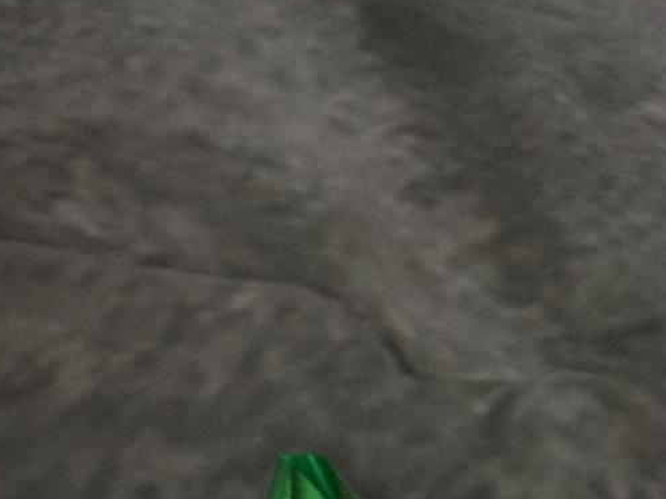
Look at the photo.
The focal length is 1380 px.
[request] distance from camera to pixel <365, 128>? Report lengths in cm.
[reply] 17.6 centimeters
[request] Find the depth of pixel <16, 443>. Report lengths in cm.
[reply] 14.8 centimeters
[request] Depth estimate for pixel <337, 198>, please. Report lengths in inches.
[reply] 6.6 inches
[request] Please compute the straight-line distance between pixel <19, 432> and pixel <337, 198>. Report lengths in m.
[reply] 0.047 meters
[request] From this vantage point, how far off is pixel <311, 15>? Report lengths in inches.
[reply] 7.4 inches
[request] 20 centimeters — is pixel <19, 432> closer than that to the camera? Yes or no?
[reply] yes
